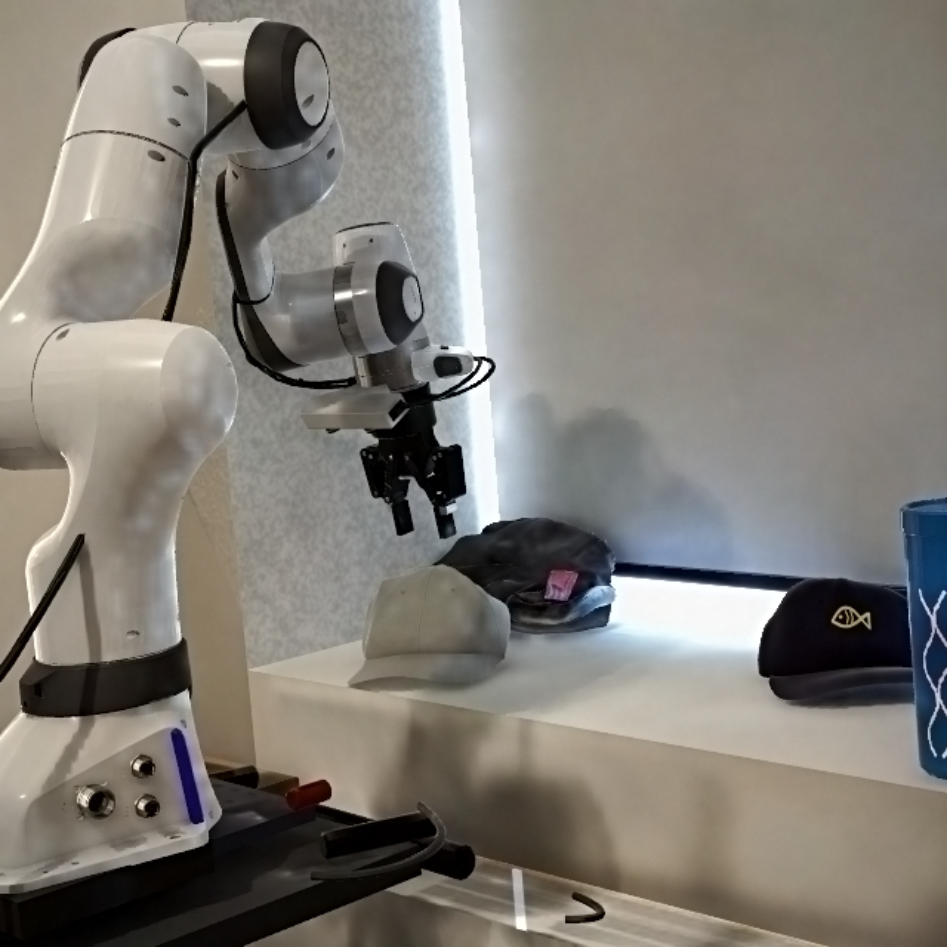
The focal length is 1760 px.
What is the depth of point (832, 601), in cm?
173.7
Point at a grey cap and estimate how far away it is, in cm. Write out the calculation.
Location: (457, 637)
Edge pixels: (365, 624), (510, 622)
Size in pixels = sqrt((510 - 365)^2 + (624 - 622)^2) = 145 px
Physical size: about 16.6 cm
Depth = focal length * physical size / size in pixels = 1760 * 16.6 / 145 = 201.5 cm
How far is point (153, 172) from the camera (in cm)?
133.6
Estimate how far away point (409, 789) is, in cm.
184.6
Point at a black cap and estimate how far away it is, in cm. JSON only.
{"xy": [823, 629], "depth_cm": 172.7}
